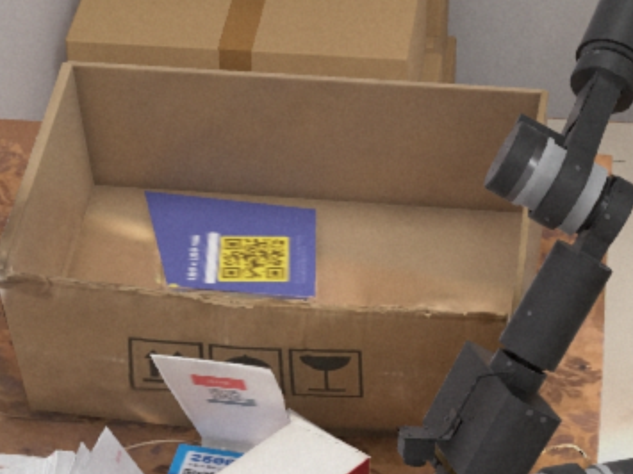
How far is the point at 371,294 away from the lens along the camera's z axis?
94.41 inches

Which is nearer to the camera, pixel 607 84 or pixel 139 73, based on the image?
pixel 607 84

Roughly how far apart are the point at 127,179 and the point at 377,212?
0.855 feet

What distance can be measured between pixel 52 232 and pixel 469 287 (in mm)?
408

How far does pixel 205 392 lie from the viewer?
2125 mm

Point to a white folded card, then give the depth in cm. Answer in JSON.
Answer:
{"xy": [211, 391], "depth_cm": 211.9}

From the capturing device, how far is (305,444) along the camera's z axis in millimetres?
2082

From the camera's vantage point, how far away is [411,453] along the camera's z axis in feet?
5.967

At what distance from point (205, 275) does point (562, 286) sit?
673mm

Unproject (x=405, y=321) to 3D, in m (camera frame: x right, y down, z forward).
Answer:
(0.077, 0.073, 2.121)

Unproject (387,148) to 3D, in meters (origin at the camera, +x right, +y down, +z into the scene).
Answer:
(0.071, -0.088, 2.465)

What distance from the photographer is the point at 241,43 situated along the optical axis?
3.324 m

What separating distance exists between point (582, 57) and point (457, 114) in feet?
1.857

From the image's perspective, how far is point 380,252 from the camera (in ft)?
8.050

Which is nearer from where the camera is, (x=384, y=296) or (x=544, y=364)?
(x=544, y=364)

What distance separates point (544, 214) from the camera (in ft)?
5.869

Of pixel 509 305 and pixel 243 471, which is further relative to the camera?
pixel 509 305

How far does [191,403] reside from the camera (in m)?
2.159
